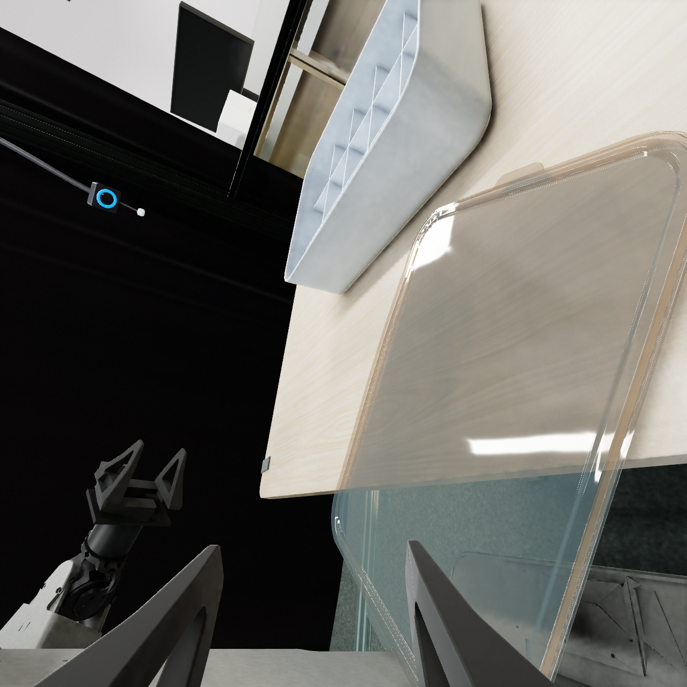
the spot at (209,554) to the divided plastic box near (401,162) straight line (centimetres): 32
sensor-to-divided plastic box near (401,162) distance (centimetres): 34
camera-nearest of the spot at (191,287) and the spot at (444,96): spot at (444,96)
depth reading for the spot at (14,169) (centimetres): 147
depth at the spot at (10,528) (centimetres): 115
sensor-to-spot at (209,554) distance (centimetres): 11
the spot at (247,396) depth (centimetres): 163
